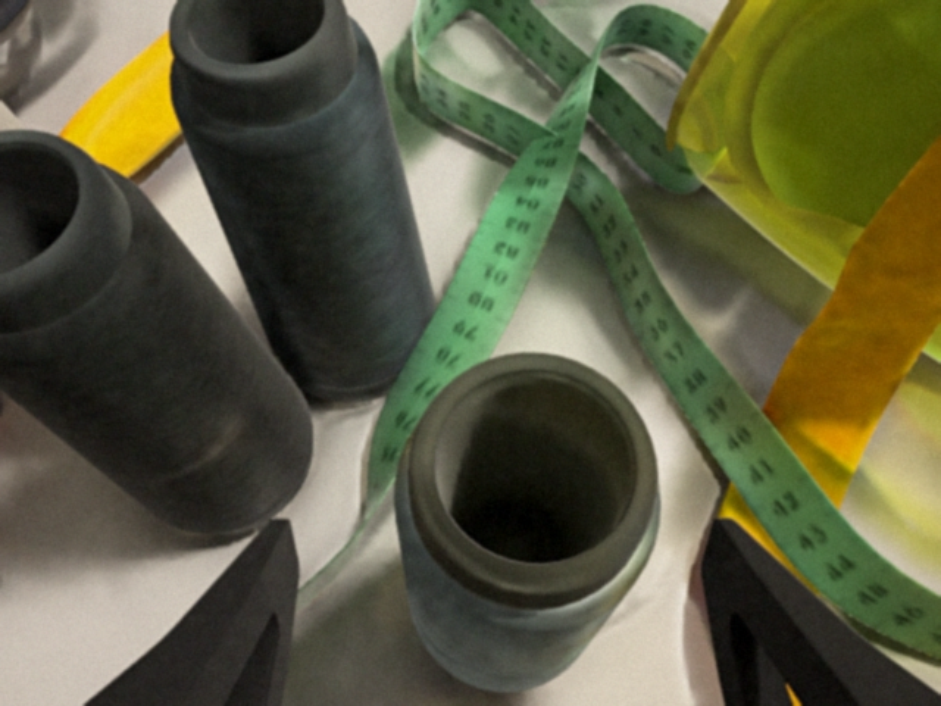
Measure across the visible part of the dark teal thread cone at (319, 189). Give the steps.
True span: about 4.1 cm
Edge pixels: (216, 214), (404, 169)
Span in the image = sqrt((404 - 216)^2 + (214 - 169)^2) = 193 px
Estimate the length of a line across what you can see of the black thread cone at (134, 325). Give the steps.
True span: about 3.9 cm
Edge pixels: (26, 411), (205, 270)
Span in the image = sqrt((205 - 26)^2 + (411 - 270)^2) = 228 px
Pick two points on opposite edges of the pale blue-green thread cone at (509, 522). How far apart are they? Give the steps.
True span: about 3.5 cm
Edge pixels: (398, 541), (661, 498)
Span in the image = sqrt((661 - 398)^2 + (541 - 498)^2) = 266 px
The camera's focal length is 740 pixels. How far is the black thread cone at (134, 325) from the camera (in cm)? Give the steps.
Depth = focal length * true span / span in the image = 740 * 3.9 / 228 = 12.7 cm
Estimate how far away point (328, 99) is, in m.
0.13
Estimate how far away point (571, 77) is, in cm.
26.8
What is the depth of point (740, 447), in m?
0.20
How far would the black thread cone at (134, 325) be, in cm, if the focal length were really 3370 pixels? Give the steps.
Depth = focal length * true span / span in the image = 3370 * 3.9 / 228 = 57.6 cm
